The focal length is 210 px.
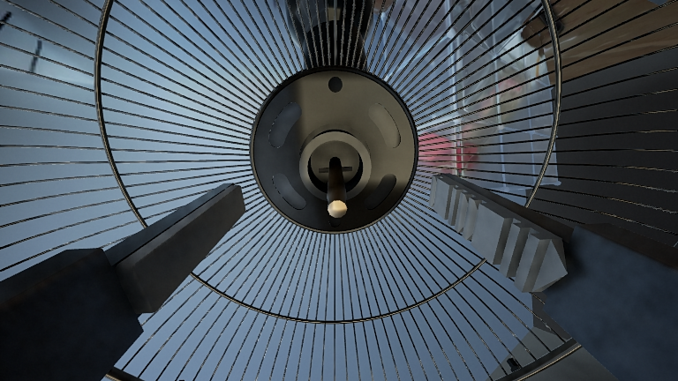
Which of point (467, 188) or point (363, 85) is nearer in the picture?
point (467, 188)

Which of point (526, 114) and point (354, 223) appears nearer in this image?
point (354, 223)

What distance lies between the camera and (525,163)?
0.142 metres

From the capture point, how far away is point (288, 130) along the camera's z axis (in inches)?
5.51

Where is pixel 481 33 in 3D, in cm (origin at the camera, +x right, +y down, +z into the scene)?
(63.1, -69.4, 92.3)

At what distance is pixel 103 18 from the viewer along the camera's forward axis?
0.349 ft

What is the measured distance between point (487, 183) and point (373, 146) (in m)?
1.128

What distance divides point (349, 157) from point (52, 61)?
0.171 meters

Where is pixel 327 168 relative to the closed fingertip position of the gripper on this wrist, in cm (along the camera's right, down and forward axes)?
(-0.7, -1.4, 4.6)

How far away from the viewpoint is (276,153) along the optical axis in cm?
14.3

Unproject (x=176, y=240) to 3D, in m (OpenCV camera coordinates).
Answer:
(-0.035, 0.011, 0.044)

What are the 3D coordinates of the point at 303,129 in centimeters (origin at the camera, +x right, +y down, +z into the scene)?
(-2.4, -4.1, 13.8)

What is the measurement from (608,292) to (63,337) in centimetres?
7.7

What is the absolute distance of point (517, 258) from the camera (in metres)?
0.043

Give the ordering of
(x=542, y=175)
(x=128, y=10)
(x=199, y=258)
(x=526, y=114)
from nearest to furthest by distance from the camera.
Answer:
(x=199, y=258) → (x=128, y=10) → (x=542, y=175) → (x=526, y=114)

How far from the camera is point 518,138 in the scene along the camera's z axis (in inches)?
46.24

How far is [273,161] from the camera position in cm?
14.5

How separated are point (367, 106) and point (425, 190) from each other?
1015 mm

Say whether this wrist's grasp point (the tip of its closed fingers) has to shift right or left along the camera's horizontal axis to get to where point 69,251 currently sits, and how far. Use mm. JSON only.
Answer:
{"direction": "left", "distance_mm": 42}

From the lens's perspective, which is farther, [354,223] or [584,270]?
[354,223]

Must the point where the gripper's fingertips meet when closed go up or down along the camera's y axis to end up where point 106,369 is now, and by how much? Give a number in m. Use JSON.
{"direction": "down", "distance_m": 0.027}

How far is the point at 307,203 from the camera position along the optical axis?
15.6 cm

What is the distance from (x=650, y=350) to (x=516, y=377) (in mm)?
203

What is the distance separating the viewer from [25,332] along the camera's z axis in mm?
25

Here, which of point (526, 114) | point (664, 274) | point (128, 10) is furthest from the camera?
point (526, 114)

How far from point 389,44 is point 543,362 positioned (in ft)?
4.286

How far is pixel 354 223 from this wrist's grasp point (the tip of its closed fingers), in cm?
8.9
